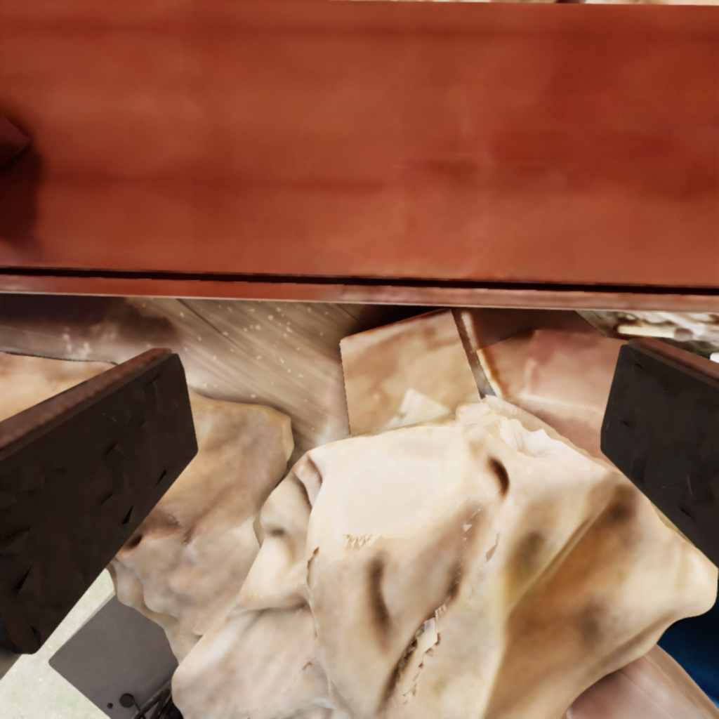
Find how much deeper the light brown block at pixel 422,387 is than point 470,644 in this image. Answer in meters. Tell me briefly.
Answer: 0.075 metres.
Find how much deeper point 602,220 is than point 574,521 in this image. Answer in meters. Tell me briefly.
Answer: 0.048 metres.
the depth at point 632,309? Answer in meters. Tell me briefly.
Answer: Approximately 0.158 metres.
